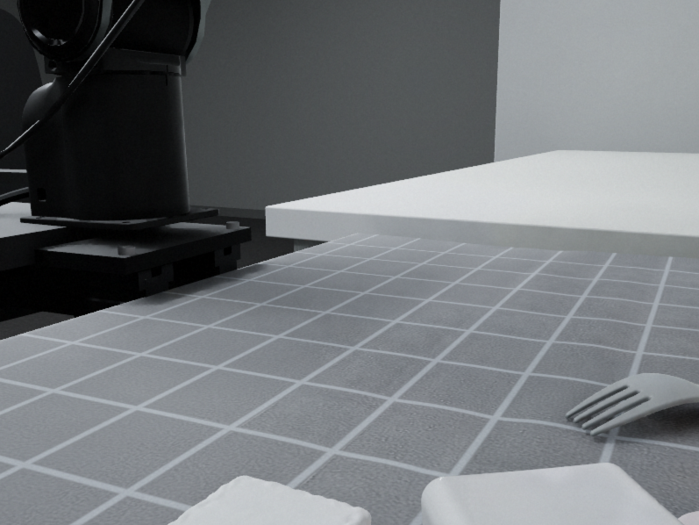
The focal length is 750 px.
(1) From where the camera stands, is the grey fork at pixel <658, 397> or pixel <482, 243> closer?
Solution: the grey fork at pixel <658, 397>
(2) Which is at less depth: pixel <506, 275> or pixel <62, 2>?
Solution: pixel <62, 2>
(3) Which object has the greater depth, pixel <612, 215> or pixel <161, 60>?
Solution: pixel <612, 215>
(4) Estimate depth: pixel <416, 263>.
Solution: 51.6 cm
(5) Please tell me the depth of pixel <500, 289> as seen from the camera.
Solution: 44.1 cm
